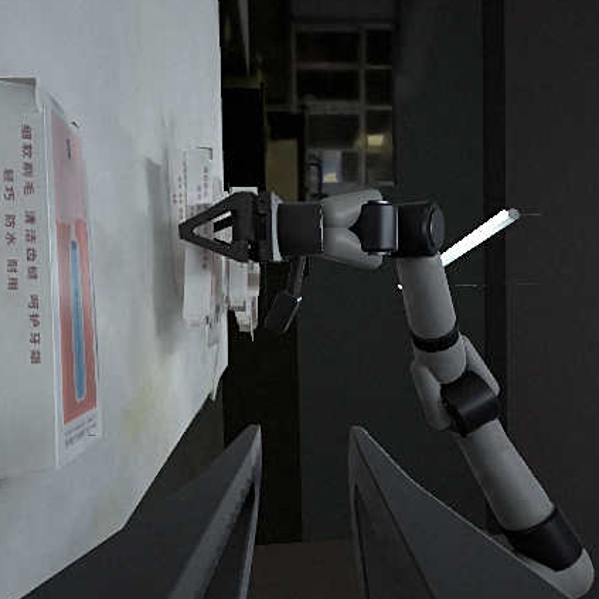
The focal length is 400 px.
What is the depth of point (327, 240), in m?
0.408
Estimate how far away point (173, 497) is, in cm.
6.8
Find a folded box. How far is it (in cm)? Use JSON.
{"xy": [43, 146], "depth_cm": 17.7}
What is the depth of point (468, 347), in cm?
58.2
